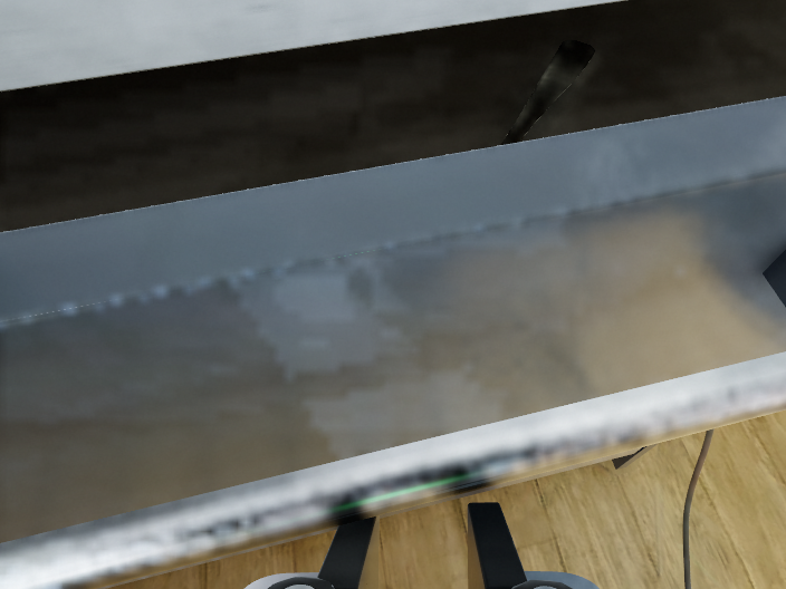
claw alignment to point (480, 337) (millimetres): right 14; up 45
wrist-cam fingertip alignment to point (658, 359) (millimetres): right 79; up 35
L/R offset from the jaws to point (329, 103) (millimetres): left 51
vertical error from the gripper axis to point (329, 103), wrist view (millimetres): up 161
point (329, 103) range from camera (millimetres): 277
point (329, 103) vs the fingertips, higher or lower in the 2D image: higher
